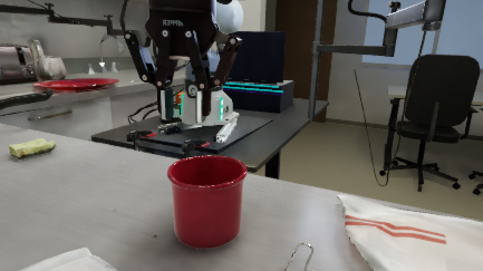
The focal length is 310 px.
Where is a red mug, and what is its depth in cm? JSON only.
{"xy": [215, 181], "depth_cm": 40.5}
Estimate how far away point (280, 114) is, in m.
1.377
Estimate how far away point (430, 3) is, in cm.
39.6
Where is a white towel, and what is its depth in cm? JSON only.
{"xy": [425, 241], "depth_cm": 35.1}
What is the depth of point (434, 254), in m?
0.334
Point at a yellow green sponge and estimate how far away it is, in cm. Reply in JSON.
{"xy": [40, 148], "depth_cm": 59.3}
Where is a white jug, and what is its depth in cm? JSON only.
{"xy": [49, 67], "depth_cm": 158.2}
